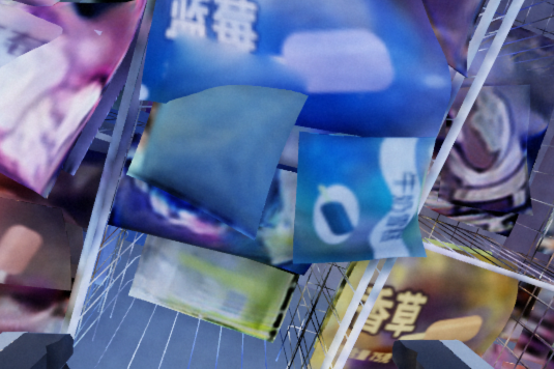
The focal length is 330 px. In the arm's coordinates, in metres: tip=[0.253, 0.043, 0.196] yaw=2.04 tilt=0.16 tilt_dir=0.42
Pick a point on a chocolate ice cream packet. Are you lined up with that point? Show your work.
Chocolate ice cream packet: pixel (31, 232)
Spot straight below the gripper: (241, 218)
Gap right in the image ≈ -0.141 m
Gap up in the image ≈ -0.026 m
Image right, in the arm's axes = (cos(yaw), sin(yaw)) = (cos(2.04), sin(2.04)) = (-0.452, 0.892)
Image up, in the arm's axes = (-sin(yaw), cos(yaw)) = (-0.892, -0.452)
Move = gap right × image right + gap up × image up = -0.141 × (-0.452, 0.892) + (-0.026) × (-0.892, -0.452) = (0.087, -0.114) m
Target = tip + move = (0.253, 0.043) + (0.087, -0.114) = (0.340, -0.071) m
Distance to move = √(0.087² + (-0.114)²) = 0.143 m
Lined up (within 0.02 m)? 0.143 ≥ 0.02, so no
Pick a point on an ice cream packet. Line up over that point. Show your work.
Ice cream packet: pixel (375, 179)
Spot straight below the gripper: (241, 218)
Gap right in the image ≈ 0.069 m
Gap up in the image ≈ 0.026 m
Image right, in the arm's axes = (cos(yaw), sin(yaw)) = (cos(2.04), sin(2.04)) = (-0.452, 0.892)
Image up, in the arm's axes = (-sin(yaw), cos(yaw)) = (-0.892, -0.452)
Move = gap right × image right + gap up × image up = 0.069 × (-0.452, 0.892) + 0.026 × (-0.892, -0.452) = (-0.054, 0.050) m
Target = tip + move = (0.253, 0.043) + (-0.054, 0.050) = (0.199, 0.093) m
Distance to move = √((-0.054)² + 0.050²) = 0.074 m
Lined up already (within 0.02 m)? 0.074 ≥ 0.02, so no
